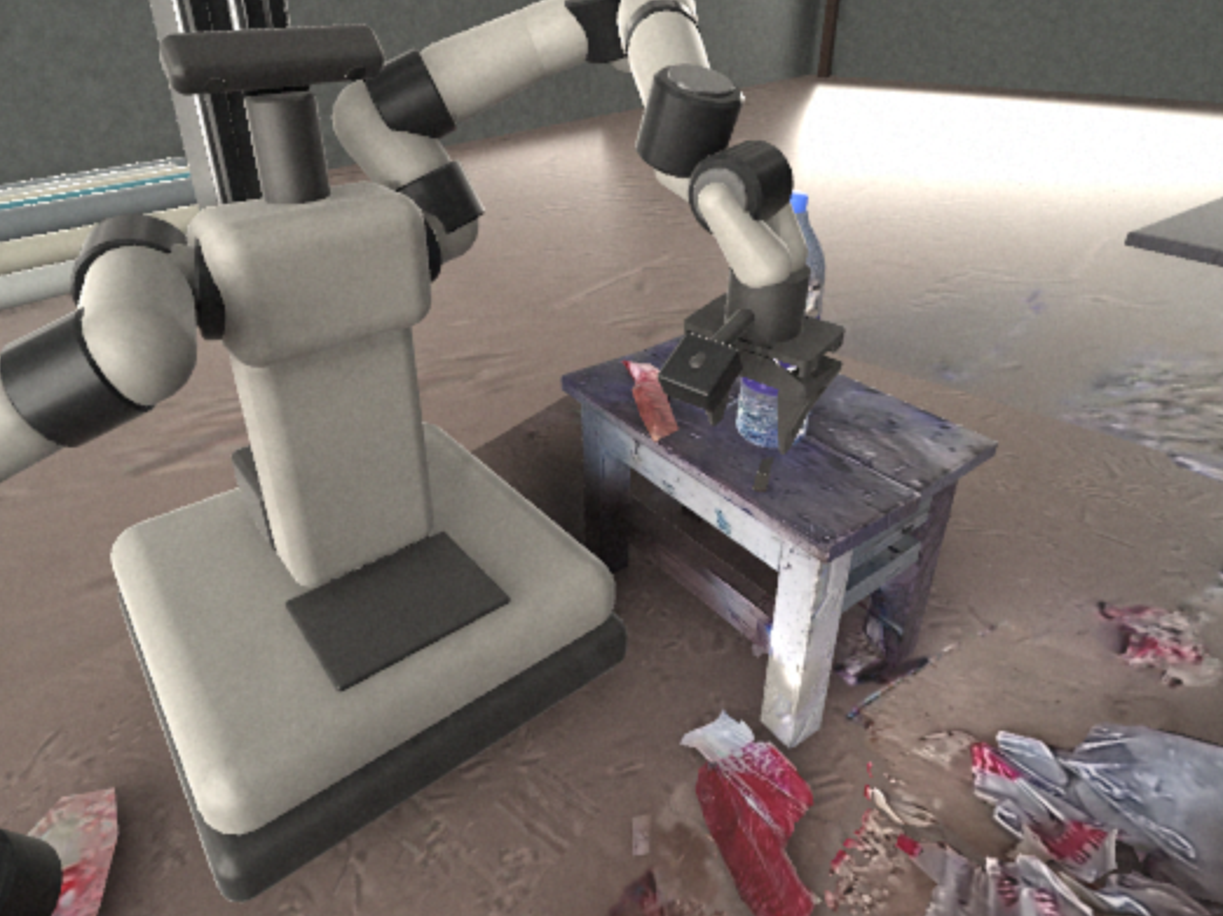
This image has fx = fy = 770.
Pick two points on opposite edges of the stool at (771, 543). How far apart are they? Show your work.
True size ≈ 46.5 cm
Edge pixels: (583, 467), (925, 605)
Size in pixels = √((925 - 583)² + (605 - 467)²) = 369 px
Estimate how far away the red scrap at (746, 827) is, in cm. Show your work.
True size ≈ 10.9 cm
Edge pixels: (705, 838), (803, 813)
Size in pixels = √((803 - 705)² + (838 - 813)²) = 101 px
Distance = focal length × true size / size in pixels = 770 × 10.9 / 101 = 83.1 cm
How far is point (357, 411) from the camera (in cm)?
78.8
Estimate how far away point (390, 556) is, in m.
0.907
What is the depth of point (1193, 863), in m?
0.747
